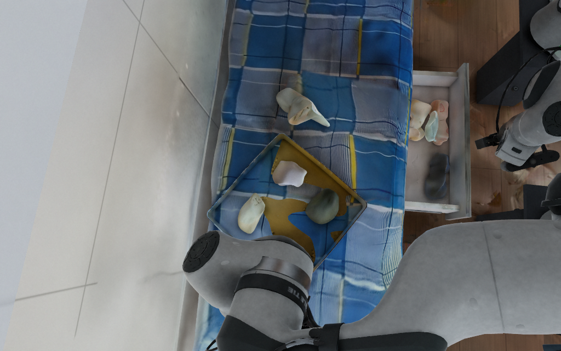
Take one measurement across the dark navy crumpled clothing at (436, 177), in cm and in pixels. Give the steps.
True size ≈ 15.0 cm
Endpoints: (434, 199), (440, 153)
Apparent size = √((440 − 434)² + (199 − 153)²) = 46 px
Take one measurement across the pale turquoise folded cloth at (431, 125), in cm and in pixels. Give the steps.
True size ≈ 10.0 cm
Endpoints: (429, 141), (434, 110)
Apparent size = √((434 − 429)² + (141 − 110)²) = 31 px
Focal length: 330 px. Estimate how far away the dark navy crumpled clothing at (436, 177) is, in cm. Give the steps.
Distance = focal length × true size ÷ apparent size = 330 × 15.0 ÷ 46 = 107.6 cm
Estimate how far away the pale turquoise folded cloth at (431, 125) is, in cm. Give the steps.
Distance = focal length × true size ÷ apparent size = 330 × 10.0 ÷ 31 = 106.5 cm
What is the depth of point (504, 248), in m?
0.300
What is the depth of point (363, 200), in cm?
78.2
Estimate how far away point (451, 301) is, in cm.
30.6
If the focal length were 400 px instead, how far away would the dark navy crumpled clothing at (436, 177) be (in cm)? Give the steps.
Distance = focal length × true size ÷ apparent size = 400 × 15.0 ÷ 46 = 130.4 cm
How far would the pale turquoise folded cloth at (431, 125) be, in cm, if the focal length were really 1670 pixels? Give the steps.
Distance = focal length × true size ÷ apparent size = 1670 × 10.0 ÷ 31 = 538.7 cm
